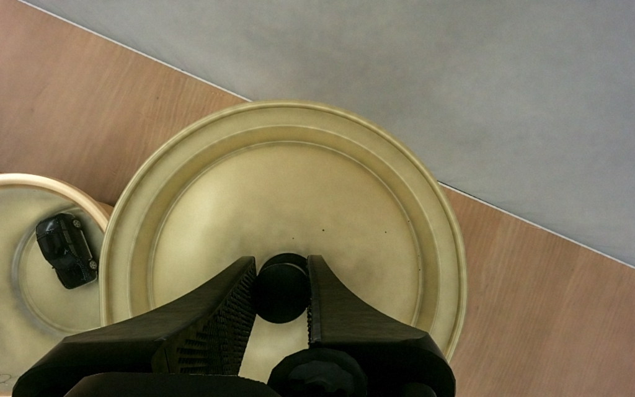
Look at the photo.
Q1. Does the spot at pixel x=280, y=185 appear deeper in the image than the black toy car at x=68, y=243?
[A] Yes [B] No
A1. [B]

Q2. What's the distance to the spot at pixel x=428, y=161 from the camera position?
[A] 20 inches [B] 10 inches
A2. [B]

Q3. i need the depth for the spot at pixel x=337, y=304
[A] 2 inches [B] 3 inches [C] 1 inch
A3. [B]

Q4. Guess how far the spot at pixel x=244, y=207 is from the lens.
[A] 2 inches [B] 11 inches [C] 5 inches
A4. [C]

